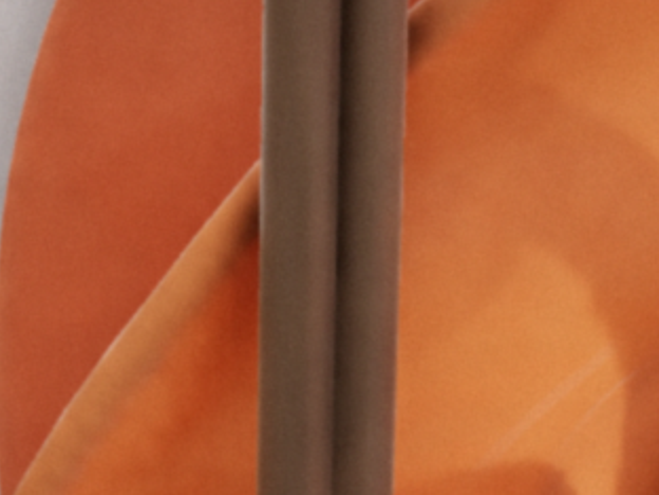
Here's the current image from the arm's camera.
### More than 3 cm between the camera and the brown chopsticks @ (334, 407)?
Yes

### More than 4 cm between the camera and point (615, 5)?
Yes

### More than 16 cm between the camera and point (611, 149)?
No

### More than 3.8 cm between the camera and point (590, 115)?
Yes

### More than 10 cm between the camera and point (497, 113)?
No

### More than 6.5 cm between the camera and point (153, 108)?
Yes

